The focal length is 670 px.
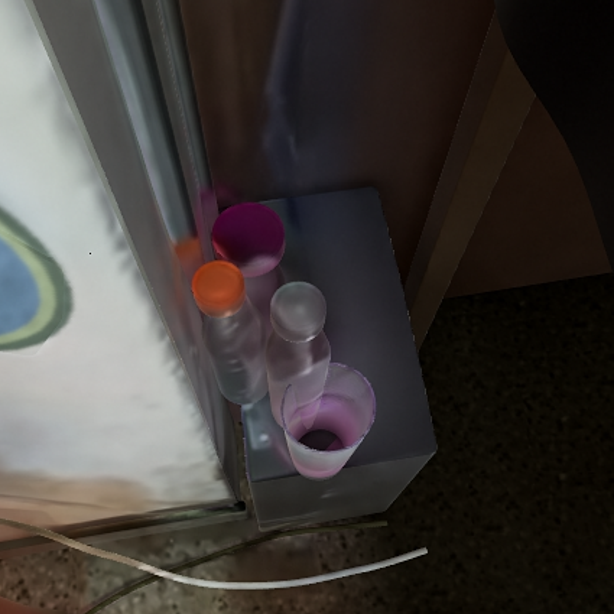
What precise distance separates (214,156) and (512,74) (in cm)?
27.8

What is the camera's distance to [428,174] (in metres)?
0.736

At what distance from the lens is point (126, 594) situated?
83.3cm

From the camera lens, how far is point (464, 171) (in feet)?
1.928

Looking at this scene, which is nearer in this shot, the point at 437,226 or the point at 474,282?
the point at 437,226

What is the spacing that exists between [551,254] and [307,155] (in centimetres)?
46.1

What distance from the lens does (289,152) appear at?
0.660 m

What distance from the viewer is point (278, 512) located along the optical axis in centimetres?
74.5

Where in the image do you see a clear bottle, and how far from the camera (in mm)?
[288, 364], 458 mm

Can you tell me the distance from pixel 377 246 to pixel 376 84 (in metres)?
0.156

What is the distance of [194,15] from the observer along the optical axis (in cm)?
50.3

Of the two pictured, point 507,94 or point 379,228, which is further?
point 379,228

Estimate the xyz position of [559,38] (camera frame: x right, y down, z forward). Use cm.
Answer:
(9.1, -9.7, 25.8)

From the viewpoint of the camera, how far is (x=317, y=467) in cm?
50.9

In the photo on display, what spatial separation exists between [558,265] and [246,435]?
0.609 meters

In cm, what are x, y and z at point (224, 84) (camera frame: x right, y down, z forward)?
(-6.9, -18.2, 56.7)

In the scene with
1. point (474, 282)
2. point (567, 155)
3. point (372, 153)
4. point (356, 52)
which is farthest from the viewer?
point (474, 282)

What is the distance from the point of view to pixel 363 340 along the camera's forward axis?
64.1 cm

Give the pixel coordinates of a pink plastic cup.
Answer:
[337, 416]
